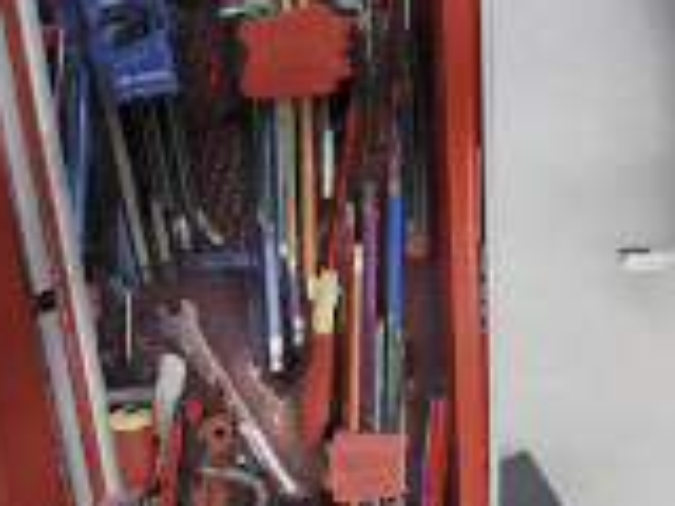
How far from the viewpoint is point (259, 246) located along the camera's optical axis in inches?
15.22

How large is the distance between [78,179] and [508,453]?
1.07 m

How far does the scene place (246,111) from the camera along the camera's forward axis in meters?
0.38

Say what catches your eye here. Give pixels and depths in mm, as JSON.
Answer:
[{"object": "mesh mat", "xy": [234, 297], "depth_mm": 399}]

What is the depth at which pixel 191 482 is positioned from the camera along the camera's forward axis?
1.358 feet

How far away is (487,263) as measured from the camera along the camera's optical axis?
14.43 inches

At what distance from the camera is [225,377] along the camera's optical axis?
1.323 feet

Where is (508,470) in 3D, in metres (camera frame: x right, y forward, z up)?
(0.262, 1.230, -0.361)

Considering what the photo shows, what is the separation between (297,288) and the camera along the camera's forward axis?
389 mm

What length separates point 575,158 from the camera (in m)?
1.20

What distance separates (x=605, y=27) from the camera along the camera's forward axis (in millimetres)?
1165

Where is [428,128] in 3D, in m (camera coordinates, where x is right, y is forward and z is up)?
(0.039, 0.387, 0.059)
